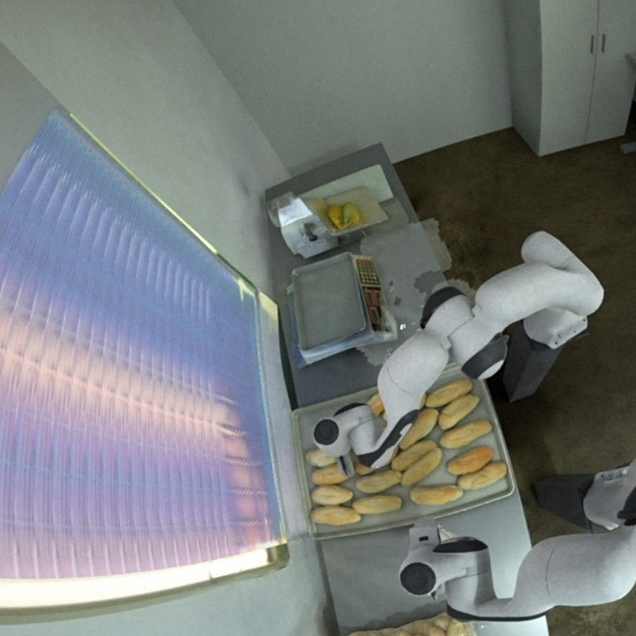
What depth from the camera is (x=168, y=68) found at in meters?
1.30

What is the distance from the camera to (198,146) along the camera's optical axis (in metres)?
1.42

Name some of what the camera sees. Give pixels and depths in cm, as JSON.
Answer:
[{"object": "metal weighing pan", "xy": [325, 304], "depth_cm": 130.2}]

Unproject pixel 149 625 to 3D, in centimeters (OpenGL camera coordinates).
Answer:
(-34.1, -58.7, -49.3)

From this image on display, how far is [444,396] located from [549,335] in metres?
0.38

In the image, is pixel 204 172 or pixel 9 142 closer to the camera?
pixel 9 142

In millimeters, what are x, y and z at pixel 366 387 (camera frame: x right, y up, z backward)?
(163, -235, -1233)

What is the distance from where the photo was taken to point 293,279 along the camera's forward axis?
4.540 ft

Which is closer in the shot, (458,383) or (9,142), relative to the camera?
(9,142)

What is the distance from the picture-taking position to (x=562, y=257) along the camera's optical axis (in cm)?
73.6

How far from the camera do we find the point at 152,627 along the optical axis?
493 millimetres

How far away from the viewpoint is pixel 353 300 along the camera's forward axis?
1261 millimetres

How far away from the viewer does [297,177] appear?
5.978ft

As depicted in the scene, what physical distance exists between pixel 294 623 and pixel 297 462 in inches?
21.86

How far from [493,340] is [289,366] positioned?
1073 mm

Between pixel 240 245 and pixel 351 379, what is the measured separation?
0.74m

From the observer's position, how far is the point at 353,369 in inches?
50.38

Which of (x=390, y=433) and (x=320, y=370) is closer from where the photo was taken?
(x=390, y=433)
